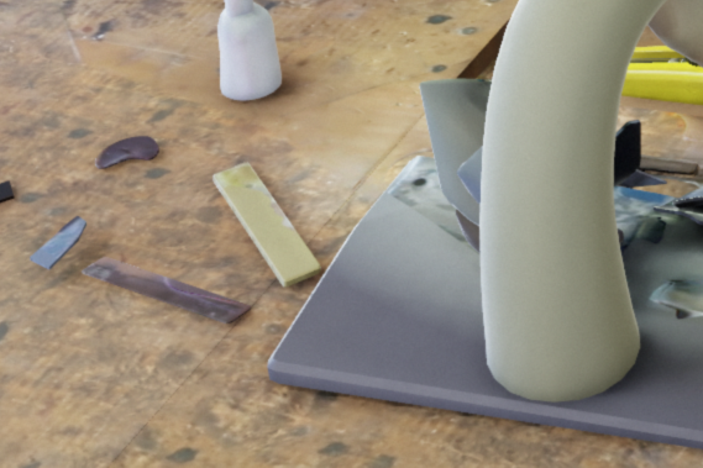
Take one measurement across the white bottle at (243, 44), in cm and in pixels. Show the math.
True span: about 2.9 cm
Endpoints: (218, 46), (276, 43)
Apparent span = sqrt((276 - 218)^2 + (46 - 43)^2) = 58 px
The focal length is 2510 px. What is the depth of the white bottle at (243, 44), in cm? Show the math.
Distance = focal length * true span / apparent span = 2510 * 2.9 / 58 = 125.5 cm
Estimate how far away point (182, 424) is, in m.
1.057
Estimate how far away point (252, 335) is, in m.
1.102
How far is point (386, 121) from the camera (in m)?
1.232
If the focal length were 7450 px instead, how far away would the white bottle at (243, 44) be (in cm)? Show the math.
Distance = focal length * true span / apparent span = 7450 * 2.9 / 58 = 372.5 cm
